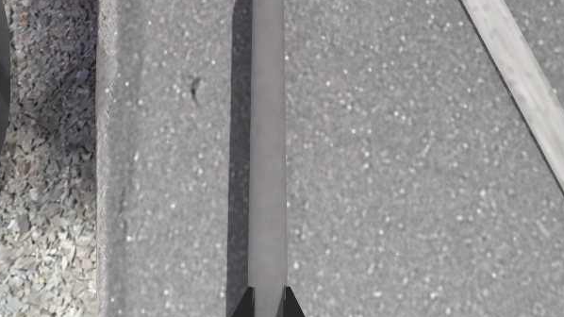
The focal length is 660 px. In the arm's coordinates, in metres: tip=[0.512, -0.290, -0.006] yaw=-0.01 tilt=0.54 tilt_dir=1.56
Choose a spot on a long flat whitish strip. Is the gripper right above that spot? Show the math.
Long flat whitish strip: pixel (478, 0)
Spot straight below the gripper: (268, 271)
Error right in the picture ~ 0.073 m
Error up in the picture ~ 0.092 m
Picture right, in the arm's axes = (cos(yaw), sin(yaw)) = (cos(-0.01), sin(-0.01)) = (1.000, -0.010)
Picture up, in the arm's axes = (-sin(yaw), cos(yaw)) = (0.010, 1.000)
Move = error right * picture right + error up * picture up = 0.073 * (1.000, -0.010) + 0.092 * (0.010, 1.000) = (0.074, 0.091) m
Goal = tip + move = (0.512, -0.290) + (0.074, 0.091) = (0.586, -0.199) m
Length of the move = sqrt(0.074**2 + 0.091**2) = 0.117 m
Lined up (within 0.02 m)? 0.117 >= 0.02, so no
